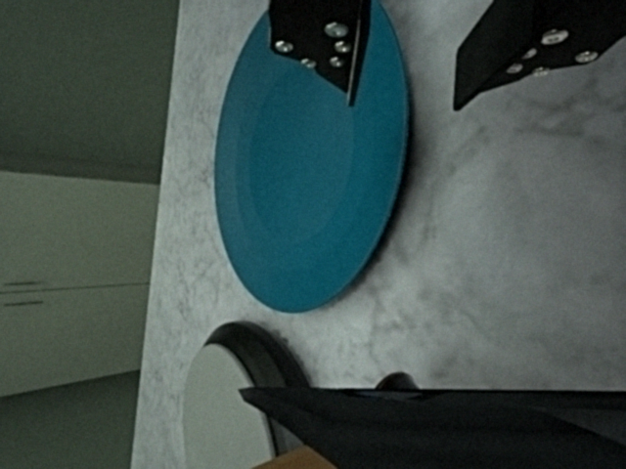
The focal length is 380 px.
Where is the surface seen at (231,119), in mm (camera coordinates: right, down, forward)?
(-84, -118, 386)

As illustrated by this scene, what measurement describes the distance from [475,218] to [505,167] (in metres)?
0.028

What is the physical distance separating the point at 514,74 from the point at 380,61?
0.409ft

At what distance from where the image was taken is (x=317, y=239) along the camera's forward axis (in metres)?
0.284

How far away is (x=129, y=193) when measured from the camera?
184.9 centimetres

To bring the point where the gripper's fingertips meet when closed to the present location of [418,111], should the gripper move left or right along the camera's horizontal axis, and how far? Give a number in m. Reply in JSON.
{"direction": "right", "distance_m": 0.027}

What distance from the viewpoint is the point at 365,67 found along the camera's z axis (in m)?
0.242

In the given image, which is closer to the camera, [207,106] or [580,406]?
[580,406]

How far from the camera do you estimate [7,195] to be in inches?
61.98

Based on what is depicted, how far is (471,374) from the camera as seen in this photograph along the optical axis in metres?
0.194

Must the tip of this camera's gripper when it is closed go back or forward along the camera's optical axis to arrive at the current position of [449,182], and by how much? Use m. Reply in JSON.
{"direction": "forward", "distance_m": 0.063}

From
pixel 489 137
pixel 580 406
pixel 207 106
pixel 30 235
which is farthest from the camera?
pixel 30 235

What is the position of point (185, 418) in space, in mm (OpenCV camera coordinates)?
(-134, 193, 394)

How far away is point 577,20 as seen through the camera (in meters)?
0.084

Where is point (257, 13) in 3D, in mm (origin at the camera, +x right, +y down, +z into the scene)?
(-55, -221, 376)

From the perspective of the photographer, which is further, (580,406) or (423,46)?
(423,46)

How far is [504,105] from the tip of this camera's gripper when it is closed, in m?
0.071

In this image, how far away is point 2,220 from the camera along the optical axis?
5.220 ft

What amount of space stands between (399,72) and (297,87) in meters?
0.120

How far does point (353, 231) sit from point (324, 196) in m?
0.046

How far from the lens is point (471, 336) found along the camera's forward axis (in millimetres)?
195

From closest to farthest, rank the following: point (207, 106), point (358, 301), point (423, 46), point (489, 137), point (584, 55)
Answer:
1. point (584, 55)
2. point (489, 137)
3. point (423, 46)
4. point (358, 301)
5. point (207, 106)

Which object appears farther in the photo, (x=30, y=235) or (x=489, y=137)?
(x=30, y=235)

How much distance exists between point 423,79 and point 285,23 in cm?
15.1

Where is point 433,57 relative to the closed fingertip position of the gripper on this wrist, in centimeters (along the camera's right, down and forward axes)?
(3.4, -4.2, 7.2)

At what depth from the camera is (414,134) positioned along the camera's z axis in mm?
224

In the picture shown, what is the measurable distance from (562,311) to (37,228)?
2.016m
